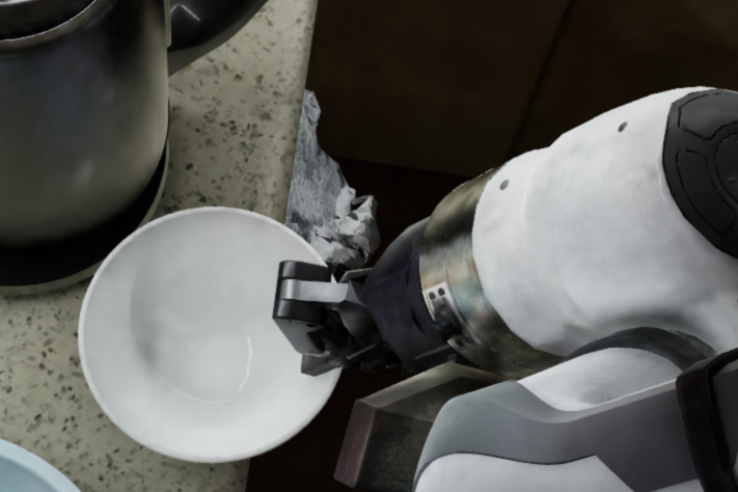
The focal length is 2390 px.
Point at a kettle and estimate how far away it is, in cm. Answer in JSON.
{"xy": [1, 35], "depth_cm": 100.0}
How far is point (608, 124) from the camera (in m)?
0.89
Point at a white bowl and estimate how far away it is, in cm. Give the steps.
Position in the image: (211, 398)
Edges: (188, 208), (225, 462)
Apparent size = √((225 - 188)² + (462 - 208)²) = 257 px
True size ≈ 12.6 cm
Depth = focal length × true size / apparent size = 2390 × 12.6 / 257 = 117.2 cm
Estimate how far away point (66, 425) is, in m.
1.18
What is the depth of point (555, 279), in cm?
90.4
